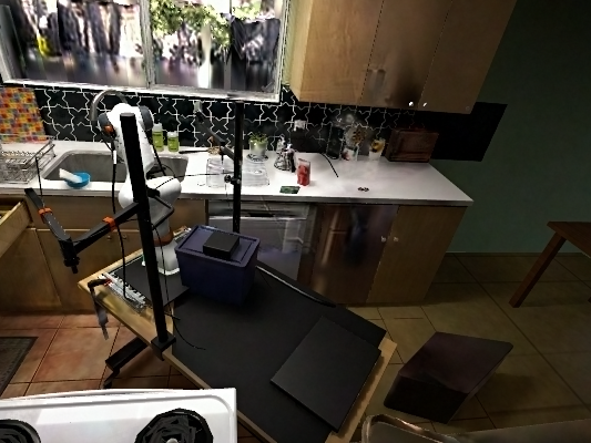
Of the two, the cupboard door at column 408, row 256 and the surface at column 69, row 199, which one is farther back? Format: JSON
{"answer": "cupboard door at column 408, row 256"}
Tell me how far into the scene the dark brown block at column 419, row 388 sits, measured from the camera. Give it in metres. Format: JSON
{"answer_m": 1.76}
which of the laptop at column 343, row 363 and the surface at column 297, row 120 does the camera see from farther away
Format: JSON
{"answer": "surface at column 297, row 120"}
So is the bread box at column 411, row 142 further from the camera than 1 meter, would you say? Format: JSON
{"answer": true}
